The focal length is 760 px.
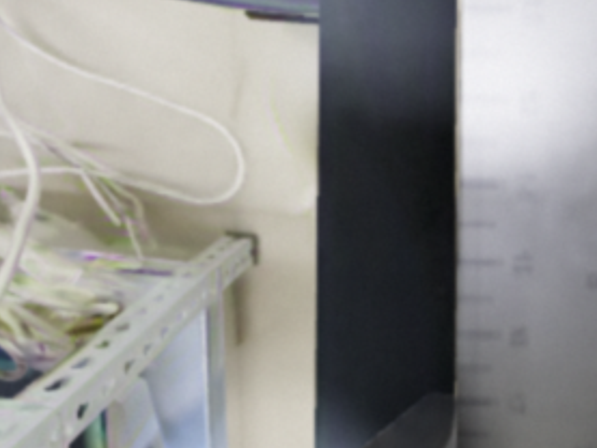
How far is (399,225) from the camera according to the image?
121 mm

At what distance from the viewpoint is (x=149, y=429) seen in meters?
0.777

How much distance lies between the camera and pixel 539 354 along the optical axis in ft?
0.312

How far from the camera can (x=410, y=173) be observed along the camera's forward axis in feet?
0.389

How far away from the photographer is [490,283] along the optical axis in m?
0.094

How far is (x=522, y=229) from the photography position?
92mm

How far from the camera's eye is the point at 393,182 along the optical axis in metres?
0.120

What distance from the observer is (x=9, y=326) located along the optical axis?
0.811 metres

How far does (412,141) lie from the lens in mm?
117
